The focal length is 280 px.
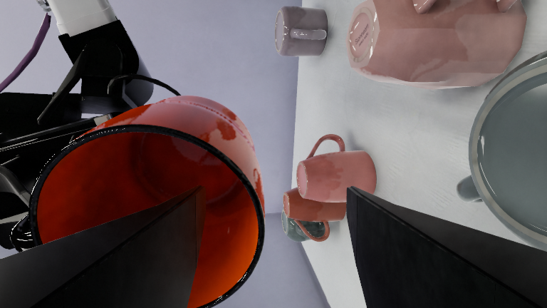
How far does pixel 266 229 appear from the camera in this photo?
911 mm

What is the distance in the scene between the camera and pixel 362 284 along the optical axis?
0.300 feet

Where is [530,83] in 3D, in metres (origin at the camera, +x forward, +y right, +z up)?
(0.136, 0.123, 0.034)

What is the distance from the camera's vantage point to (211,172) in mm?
189

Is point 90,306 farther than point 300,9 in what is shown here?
No

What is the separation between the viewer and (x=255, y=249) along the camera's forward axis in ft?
0.376

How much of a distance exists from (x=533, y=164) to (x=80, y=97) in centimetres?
34.4

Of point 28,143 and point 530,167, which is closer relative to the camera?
point 530,167

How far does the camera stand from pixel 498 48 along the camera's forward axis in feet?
0.701

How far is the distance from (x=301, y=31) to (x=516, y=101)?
434 mm

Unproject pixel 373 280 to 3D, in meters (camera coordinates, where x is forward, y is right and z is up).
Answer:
(0.082, 0.029, -0.037)

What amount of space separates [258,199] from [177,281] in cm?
3.8

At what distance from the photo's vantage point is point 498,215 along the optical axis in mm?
155

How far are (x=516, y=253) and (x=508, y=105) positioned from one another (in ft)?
0.442

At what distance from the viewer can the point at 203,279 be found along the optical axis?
5.40 inches

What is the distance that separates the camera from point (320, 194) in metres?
0.419
